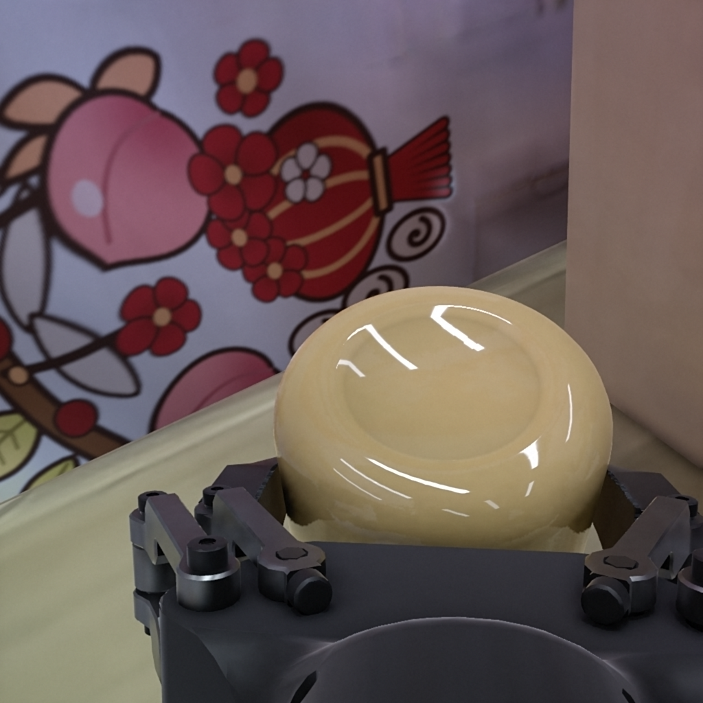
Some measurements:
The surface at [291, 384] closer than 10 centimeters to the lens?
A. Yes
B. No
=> B. No
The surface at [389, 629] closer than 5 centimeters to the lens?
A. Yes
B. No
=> B. No
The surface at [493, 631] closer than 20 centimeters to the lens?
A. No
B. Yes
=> B. Yes
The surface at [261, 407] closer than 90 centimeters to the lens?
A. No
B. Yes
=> B. Yes
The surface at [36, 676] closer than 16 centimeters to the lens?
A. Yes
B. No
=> B. No
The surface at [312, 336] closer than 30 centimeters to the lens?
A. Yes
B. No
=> A. Yes
